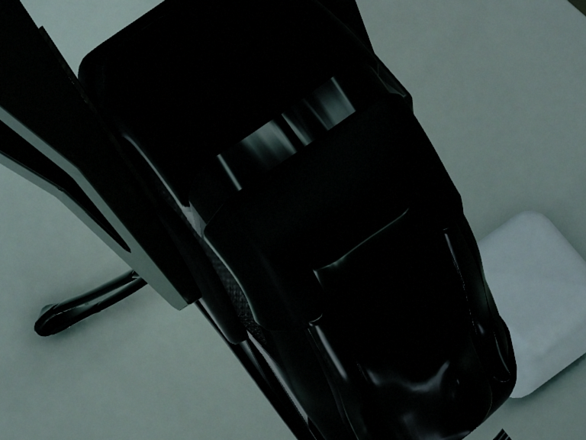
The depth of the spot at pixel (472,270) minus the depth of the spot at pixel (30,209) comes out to -24.4 cm.
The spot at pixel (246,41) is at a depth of 45.6 cm.
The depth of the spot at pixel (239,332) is 47.9 cm.
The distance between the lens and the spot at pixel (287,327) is 45.4 cm.
